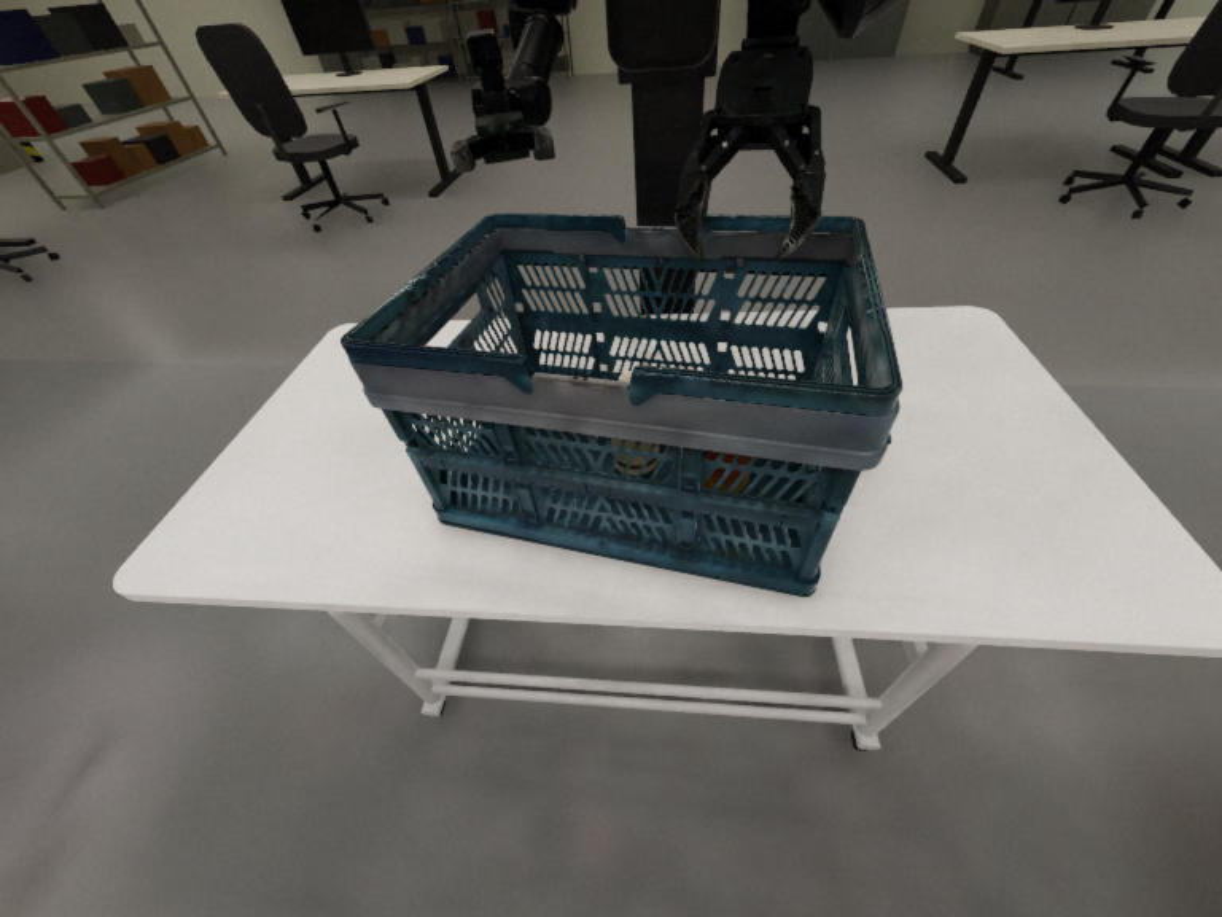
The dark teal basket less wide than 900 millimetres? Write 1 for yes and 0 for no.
1

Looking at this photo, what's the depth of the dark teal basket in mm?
about 383 millimetres

